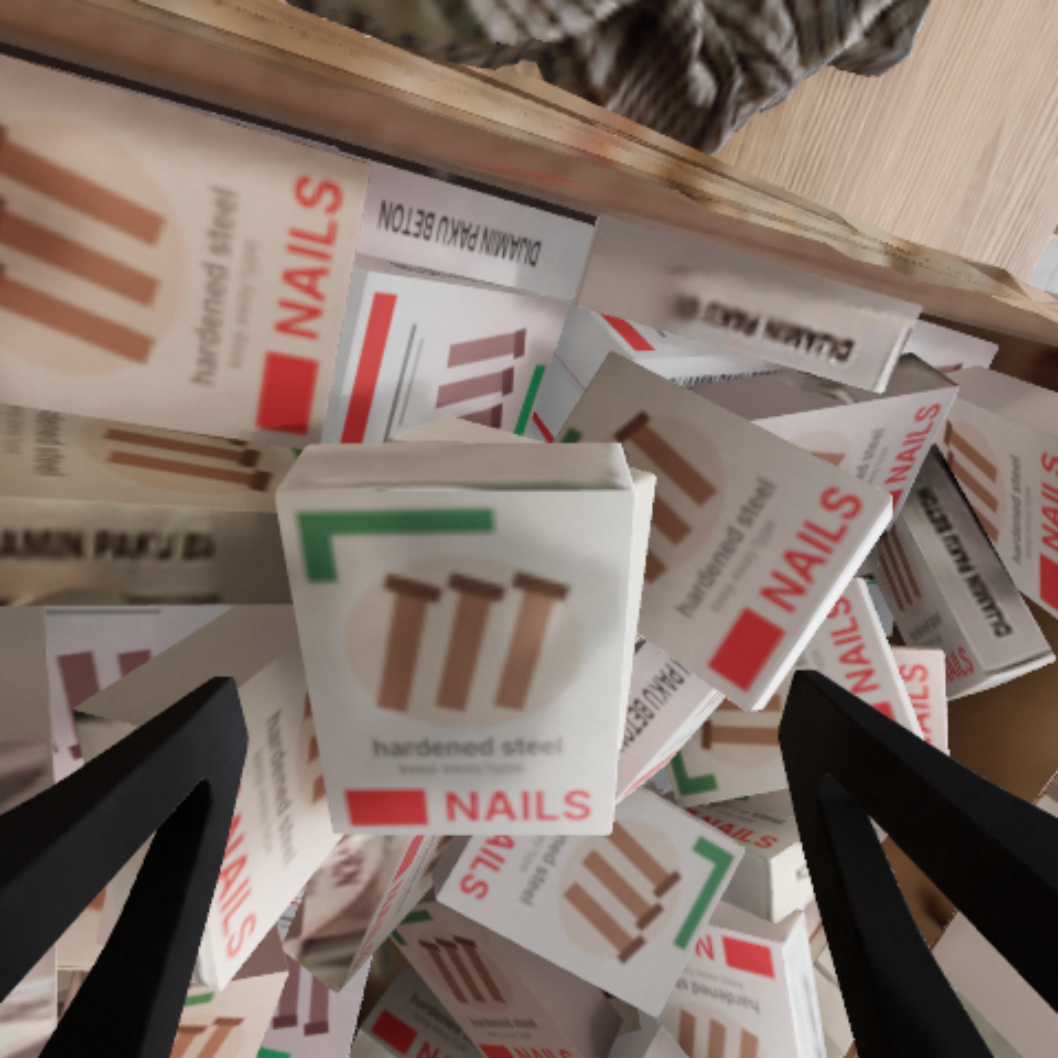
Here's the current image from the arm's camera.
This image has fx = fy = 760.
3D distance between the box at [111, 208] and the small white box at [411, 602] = 3.9 in.
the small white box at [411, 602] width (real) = 2.6 in.
